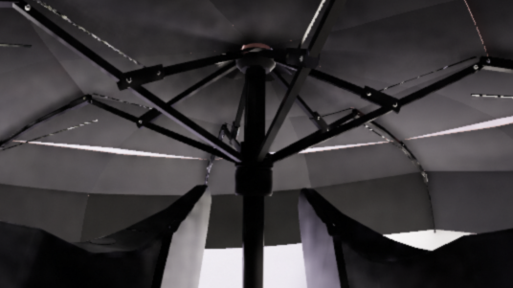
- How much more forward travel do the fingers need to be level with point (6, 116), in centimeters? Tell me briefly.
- To be level with point (6, 116), the gripper must still advance 4.1 cm.
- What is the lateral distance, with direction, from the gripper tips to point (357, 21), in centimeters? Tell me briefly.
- The lateral offset of point (357, 21) from the gripper fingertips is 3.8 cm to the right.
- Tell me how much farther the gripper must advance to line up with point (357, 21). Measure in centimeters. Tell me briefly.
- Depth-wise, along the approach, point (357, 21) lies in front of the fingers by 2.3 cm.
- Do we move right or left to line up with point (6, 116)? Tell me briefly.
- With respect to the fingers, point (6, 116) is located on the left.
